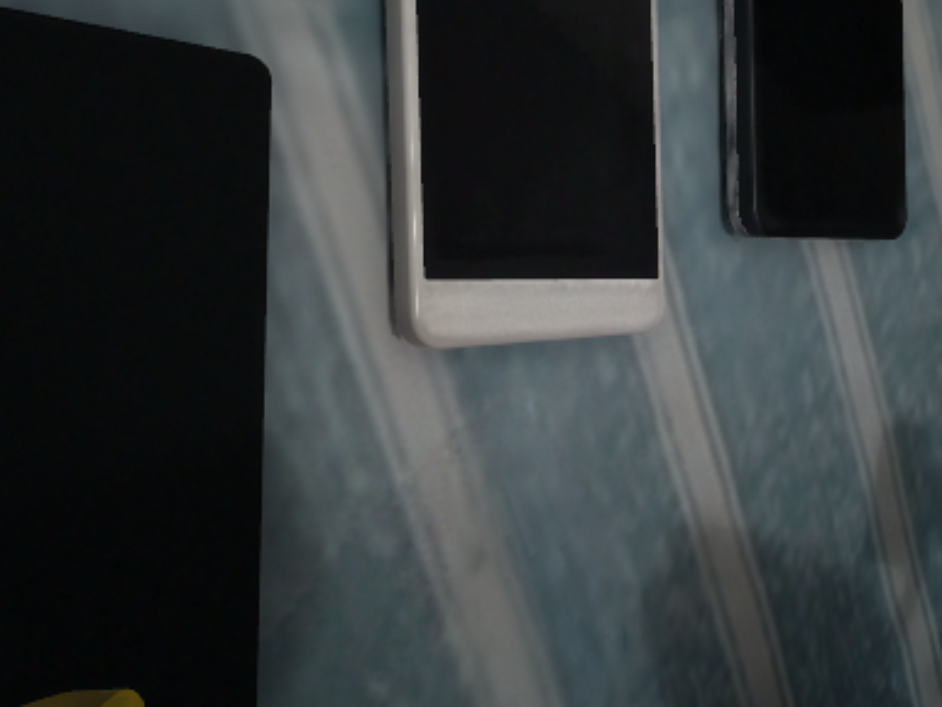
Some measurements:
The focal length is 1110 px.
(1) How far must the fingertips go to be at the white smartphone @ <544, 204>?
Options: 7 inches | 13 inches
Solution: 7 inches
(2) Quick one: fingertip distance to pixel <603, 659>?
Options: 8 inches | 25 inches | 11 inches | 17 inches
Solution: 8 inches
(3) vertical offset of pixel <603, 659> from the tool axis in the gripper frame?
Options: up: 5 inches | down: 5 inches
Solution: down: 5 inches
